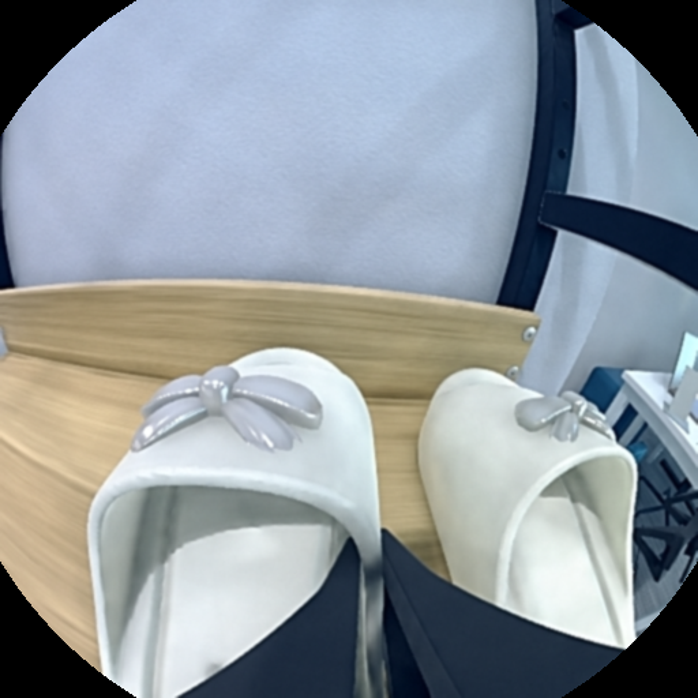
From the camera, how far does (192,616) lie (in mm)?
50

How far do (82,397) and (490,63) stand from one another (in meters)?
0.407

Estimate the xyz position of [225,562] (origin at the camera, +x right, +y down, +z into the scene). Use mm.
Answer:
(-43, 74, 71)

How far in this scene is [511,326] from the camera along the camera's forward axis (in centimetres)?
18.0

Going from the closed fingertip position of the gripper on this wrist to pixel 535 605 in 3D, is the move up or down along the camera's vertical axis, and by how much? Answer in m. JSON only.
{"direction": "down", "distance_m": 0.043}

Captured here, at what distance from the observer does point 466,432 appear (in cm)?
11.4

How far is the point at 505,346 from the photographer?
0.189 m

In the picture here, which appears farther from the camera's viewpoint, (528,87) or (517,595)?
(528,87)

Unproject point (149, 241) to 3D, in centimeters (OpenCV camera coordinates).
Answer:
(-15.8, -8.5, 17.3)

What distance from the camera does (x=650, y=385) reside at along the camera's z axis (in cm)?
52.4

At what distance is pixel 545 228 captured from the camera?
0.152 metres

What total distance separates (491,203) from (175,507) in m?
0.259

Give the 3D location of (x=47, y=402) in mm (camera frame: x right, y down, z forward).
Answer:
(-256, 46, 136)

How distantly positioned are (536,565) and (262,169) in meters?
0.269

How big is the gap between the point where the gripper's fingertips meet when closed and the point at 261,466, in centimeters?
5.1

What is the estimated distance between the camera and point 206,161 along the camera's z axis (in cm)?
14.7

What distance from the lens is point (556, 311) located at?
8.62 inches

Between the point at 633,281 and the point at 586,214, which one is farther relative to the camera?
the point at 633,281

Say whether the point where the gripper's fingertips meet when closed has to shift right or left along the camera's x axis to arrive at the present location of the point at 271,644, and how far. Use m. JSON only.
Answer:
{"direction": "left", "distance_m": 0.016}

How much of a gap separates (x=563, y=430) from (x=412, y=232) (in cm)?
15.6

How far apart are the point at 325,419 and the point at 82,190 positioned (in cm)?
28.1

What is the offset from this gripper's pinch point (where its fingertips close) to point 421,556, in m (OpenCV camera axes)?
(0.030, 0.039, 0.035)

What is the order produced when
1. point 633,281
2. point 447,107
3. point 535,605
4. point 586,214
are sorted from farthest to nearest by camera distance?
point 633,281 → point 447,107 → point 586,214 → point 535,605

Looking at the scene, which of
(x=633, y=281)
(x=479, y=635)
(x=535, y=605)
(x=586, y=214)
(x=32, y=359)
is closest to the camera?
(x=479, y=635)

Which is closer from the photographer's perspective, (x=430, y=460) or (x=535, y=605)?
(x=535, y=605)

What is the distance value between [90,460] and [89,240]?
187 mm

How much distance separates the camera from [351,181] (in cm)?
16.4
